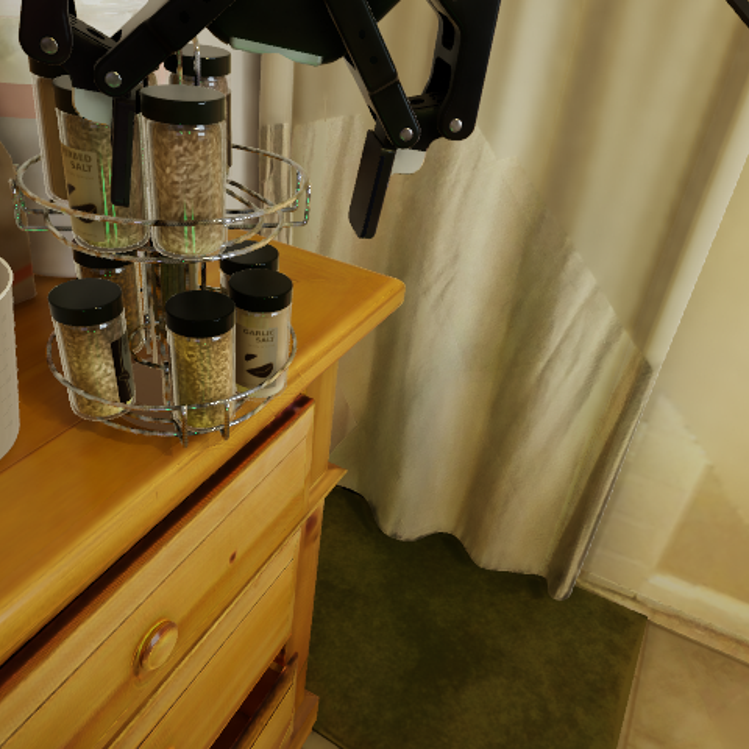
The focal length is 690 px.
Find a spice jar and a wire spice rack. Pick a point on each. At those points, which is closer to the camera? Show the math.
Spice jar: pixel (172, 173), depth ≈ 37.4 cm
Wire spice rack: pixel (155, 389), depth ≈ 52.7 cm
Comparison: 37.4 < 52.7
Closer: spice jar
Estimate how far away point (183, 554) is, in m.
0.58
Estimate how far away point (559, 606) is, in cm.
149.5
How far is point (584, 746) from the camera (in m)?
1.24
